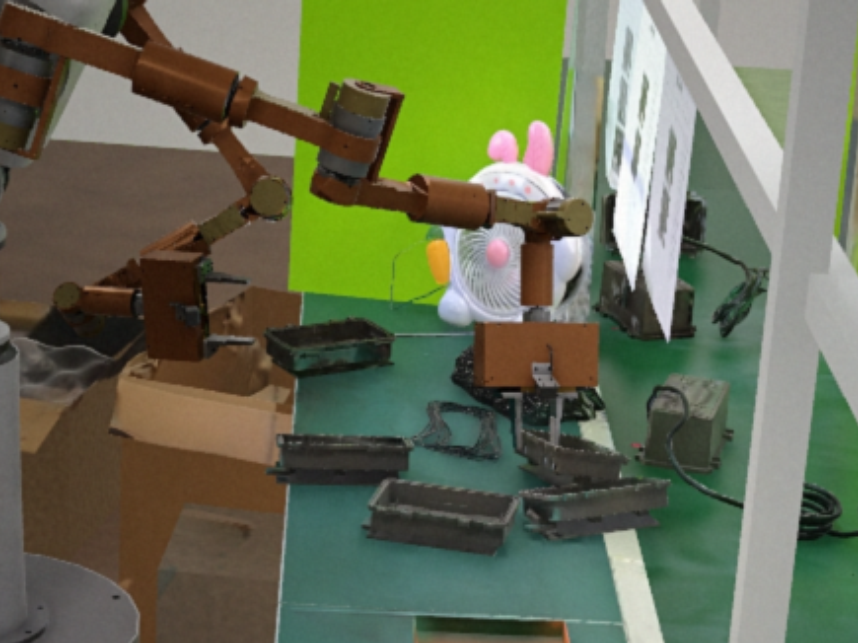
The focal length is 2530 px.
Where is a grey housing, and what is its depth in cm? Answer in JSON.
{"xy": [326, 468], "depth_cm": 325.9}
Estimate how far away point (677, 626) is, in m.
2.947
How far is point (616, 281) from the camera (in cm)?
399.0
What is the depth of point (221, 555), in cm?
388.2
